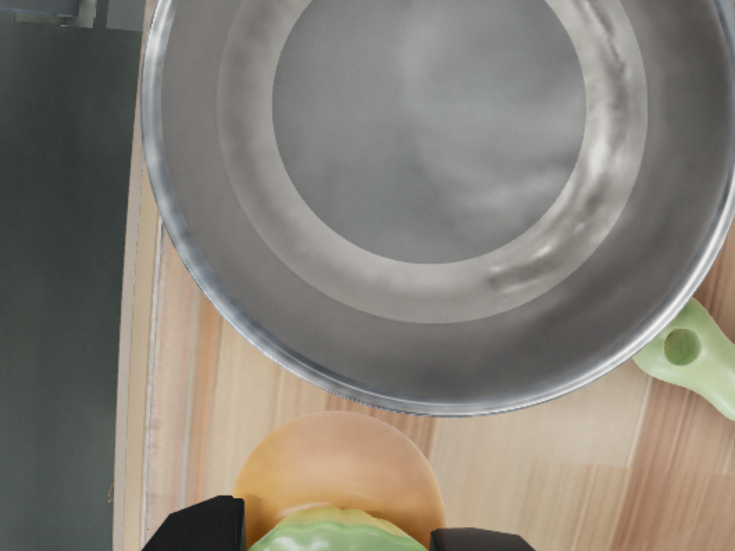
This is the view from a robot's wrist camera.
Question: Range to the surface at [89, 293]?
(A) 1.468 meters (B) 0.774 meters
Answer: B

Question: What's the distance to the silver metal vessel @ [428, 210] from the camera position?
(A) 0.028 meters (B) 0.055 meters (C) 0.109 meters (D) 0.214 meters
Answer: D

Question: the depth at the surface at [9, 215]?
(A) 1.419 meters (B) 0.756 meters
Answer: B

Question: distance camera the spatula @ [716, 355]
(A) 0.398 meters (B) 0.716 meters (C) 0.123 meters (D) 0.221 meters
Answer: D

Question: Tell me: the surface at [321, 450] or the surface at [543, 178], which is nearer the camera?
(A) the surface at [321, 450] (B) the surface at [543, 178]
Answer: A

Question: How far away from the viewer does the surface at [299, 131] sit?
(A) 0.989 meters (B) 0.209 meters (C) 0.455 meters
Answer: B

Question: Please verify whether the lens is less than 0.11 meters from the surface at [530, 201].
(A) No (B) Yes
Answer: A

